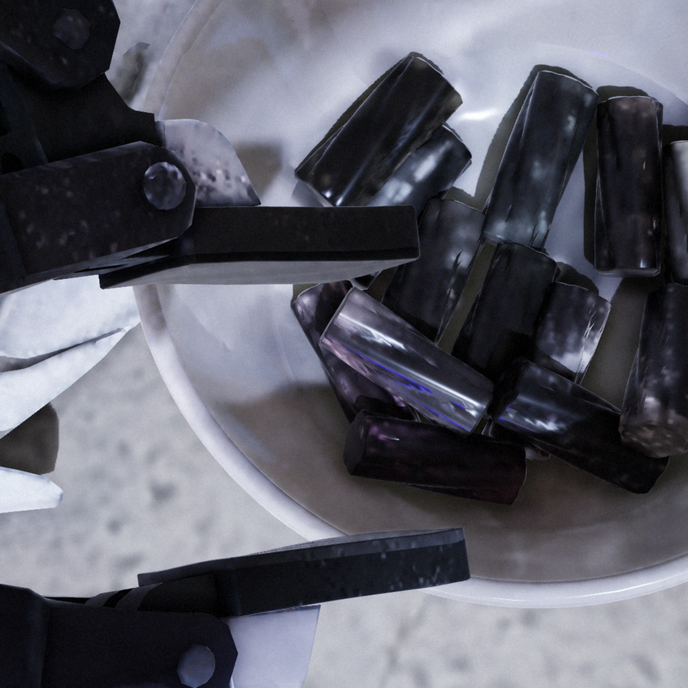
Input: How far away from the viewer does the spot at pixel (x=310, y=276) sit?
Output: 217 millimetres, roughly.
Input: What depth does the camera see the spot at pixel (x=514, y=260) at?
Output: Its depth is about 370 millimetres.
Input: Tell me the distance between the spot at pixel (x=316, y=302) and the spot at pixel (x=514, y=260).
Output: My estimate is 47 millimetres.
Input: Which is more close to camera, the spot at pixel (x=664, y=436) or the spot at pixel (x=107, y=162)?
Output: Closer: the spot at pixel (x=107, y=162)
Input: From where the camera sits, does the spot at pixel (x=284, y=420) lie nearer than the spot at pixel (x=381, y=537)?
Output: no
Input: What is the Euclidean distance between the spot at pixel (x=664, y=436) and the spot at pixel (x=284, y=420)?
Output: They're about 81 millimetres apart.
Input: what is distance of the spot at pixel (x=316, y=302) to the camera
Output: About 367 millimetres.
